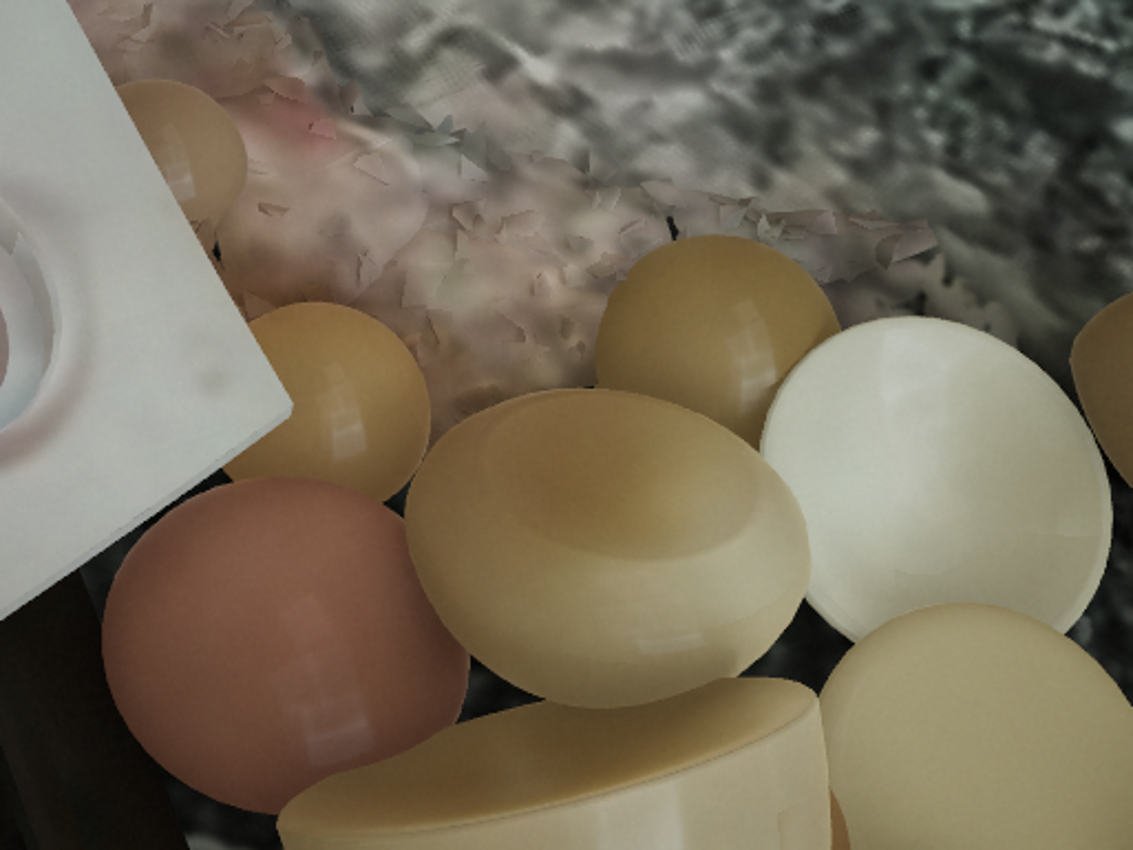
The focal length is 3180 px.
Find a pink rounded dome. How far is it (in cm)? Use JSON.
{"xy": [305, 590], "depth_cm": 37.2}
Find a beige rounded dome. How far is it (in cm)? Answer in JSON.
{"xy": [617, 579], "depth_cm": 36.5}
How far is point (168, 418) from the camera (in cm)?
36.1
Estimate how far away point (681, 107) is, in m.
0.437
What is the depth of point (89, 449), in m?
0.355
